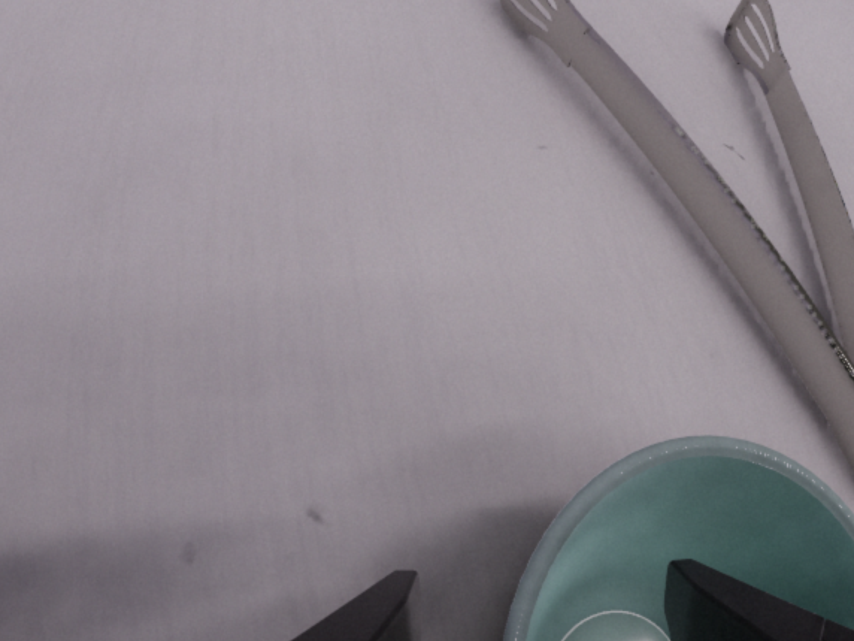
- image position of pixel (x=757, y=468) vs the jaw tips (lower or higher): higher
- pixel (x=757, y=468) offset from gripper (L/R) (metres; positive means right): 0.044
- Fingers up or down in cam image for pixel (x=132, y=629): down
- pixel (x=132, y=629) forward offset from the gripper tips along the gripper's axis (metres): 0.016
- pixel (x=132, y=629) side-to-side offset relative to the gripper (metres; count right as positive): -0.095
